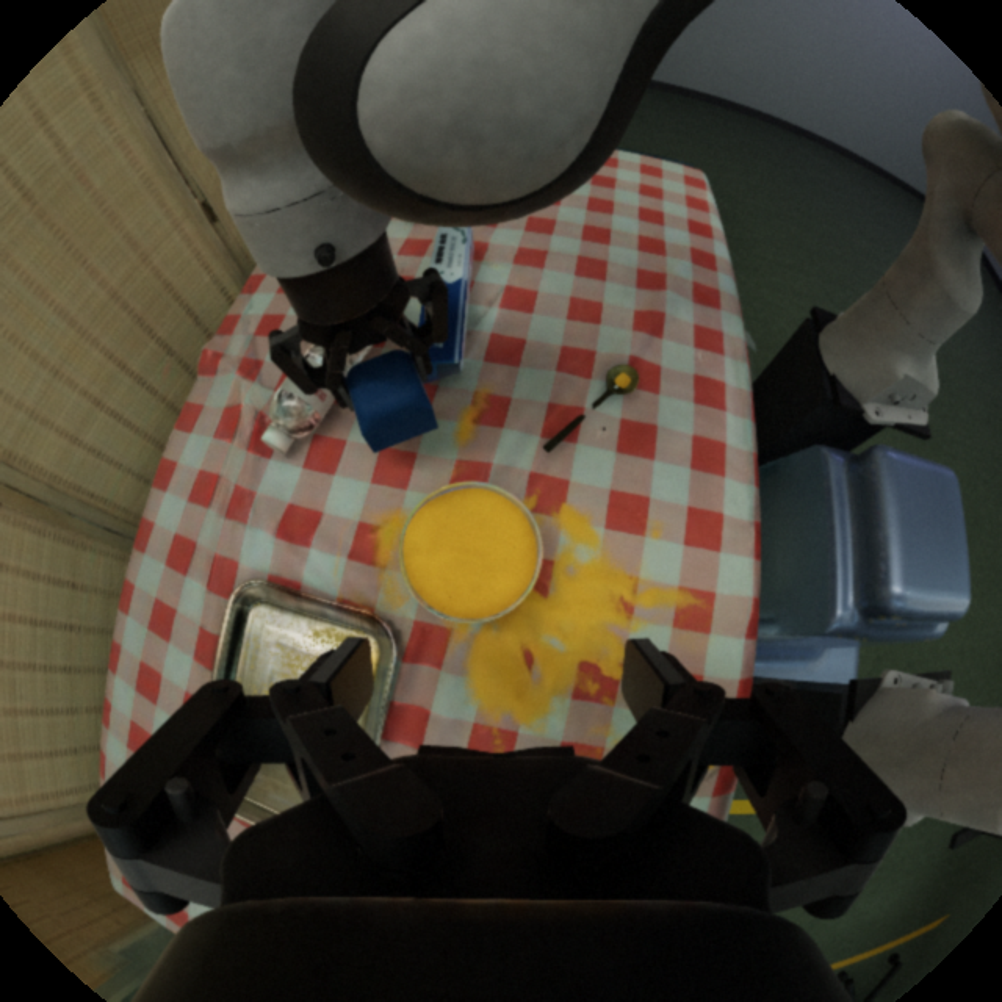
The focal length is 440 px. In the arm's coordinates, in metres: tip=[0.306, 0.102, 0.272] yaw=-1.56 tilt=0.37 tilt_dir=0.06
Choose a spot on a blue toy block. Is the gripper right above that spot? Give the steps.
Blue toy block: at (407, 407)
Where the gripper would land: (504, 645)
Offset right in the picture ≈ -0.074 m
Offset up in the picture ≈ 0.179 m
Picture right, in the arm's axes = (cos(yaw), sin(yaw)) = (cos(-1.56), sin(-1.56)) = (0.011, -1.000)
Picture up, in the arm's axes = (-sin(yaw), cos(yaw)) = (1.000, 0.011)
Move = offset right × picture right + offset up × picture up = -0.074 × (0.011, -1.000) + 0.179 × (1.000, 0.011) = (0.178, 0.076) m
New position = tip + move = (0.306, 0.102) + (0.178, 0.076) = (0.484, 0.178) m
Length of the move = √(0.178² + 0.076²) = 0.194 m
Lined up (within 0.02 m)? 0.194 ≥ 0.02, so no
